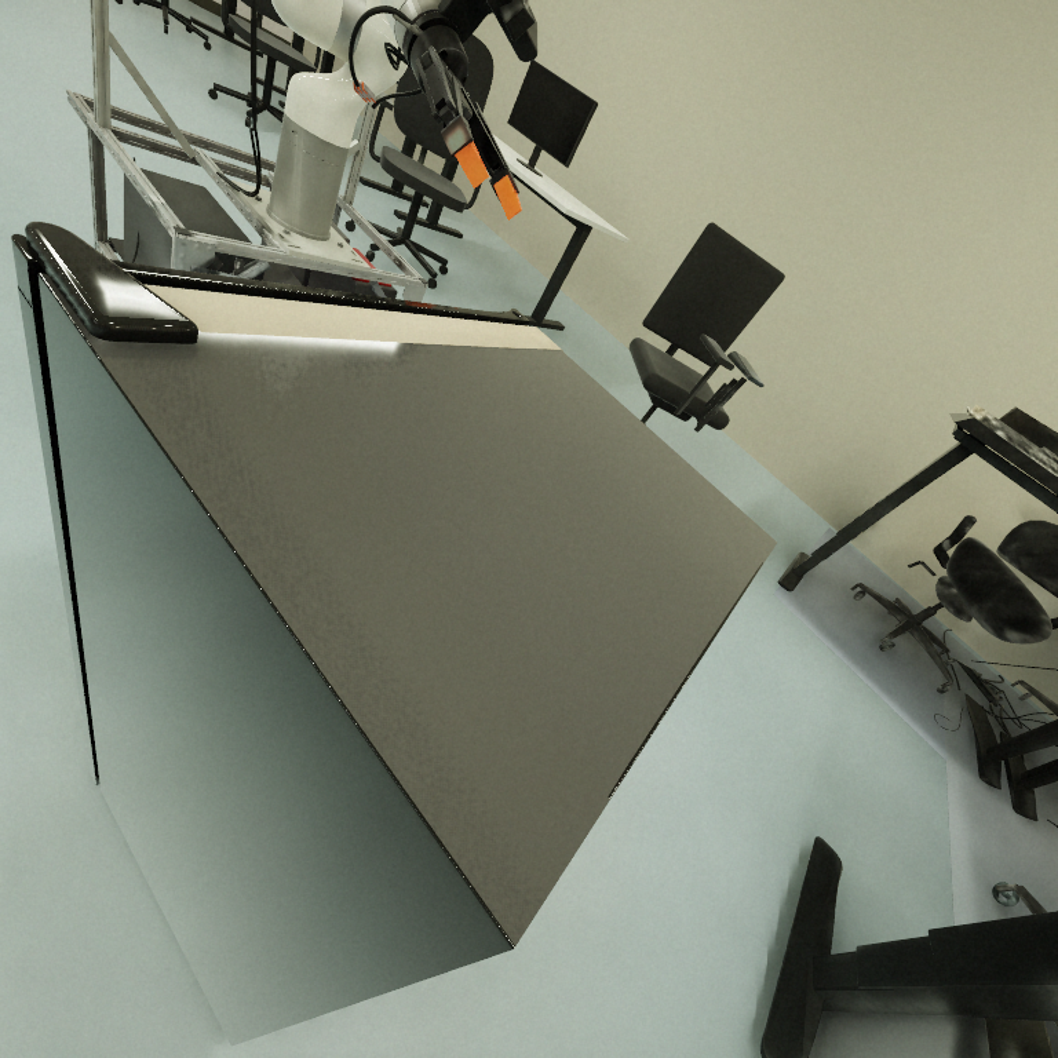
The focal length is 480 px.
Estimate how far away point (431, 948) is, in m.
0.190
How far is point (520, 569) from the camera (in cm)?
28.2
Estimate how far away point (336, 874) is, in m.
0.230
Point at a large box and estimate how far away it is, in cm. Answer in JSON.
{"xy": [316, 561], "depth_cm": 21.8}
